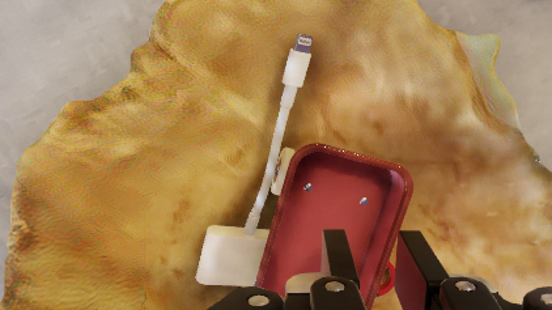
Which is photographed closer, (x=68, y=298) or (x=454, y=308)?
(x=454, y=308)

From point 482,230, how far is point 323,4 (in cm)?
12.9

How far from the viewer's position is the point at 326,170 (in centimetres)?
21.3

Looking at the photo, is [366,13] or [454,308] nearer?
[454,308]

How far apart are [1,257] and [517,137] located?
0.784ft

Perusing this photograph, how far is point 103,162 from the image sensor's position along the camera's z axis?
0.204 metres

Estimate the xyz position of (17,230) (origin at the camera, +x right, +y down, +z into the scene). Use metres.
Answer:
(-0.094, 0.028, 0.197)

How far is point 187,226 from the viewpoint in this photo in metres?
0.234

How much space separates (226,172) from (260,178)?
0.016 m

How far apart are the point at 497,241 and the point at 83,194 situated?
0.183 meters

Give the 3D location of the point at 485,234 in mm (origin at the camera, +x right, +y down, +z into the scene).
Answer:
(100, 38, 240)

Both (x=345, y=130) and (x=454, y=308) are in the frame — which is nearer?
(x=454, y=308)

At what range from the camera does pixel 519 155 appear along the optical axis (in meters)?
0.210

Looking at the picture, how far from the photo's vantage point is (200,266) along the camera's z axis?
23.1 centimetres

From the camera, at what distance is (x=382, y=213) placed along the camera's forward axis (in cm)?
21.7

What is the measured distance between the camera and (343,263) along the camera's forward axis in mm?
140

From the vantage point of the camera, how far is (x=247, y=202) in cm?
24.0
